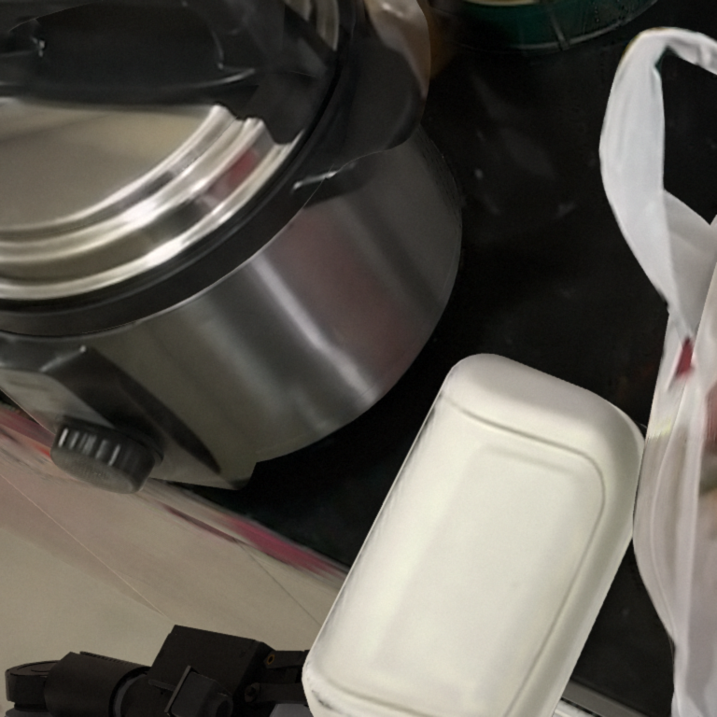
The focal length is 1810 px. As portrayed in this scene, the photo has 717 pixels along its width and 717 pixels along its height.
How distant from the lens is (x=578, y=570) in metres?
0.85

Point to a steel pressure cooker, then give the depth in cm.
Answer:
(273, 337), 88.8 cm

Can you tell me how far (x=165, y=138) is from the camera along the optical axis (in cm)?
83.0

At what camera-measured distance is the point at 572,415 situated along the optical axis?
0.86 meters

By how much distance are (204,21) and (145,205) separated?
3.98 inches

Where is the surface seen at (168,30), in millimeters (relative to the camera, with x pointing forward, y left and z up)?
(853, 90, 155)

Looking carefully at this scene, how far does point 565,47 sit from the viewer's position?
1.05m

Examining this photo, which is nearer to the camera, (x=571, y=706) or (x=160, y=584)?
(x=571, y=706)

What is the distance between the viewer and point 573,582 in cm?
84.9

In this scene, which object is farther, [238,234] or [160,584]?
[160,584]

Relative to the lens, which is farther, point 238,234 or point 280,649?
point 280,649

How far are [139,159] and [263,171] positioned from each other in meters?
0.06

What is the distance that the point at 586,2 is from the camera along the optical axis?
102.7cm

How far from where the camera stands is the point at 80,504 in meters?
1.43

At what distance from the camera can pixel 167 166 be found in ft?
2.69

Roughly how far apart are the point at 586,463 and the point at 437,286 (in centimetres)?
15.0

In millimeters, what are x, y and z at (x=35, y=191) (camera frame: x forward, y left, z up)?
(844, 150, 78)

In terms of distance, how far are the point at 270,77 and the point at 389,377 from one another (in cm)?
19.9
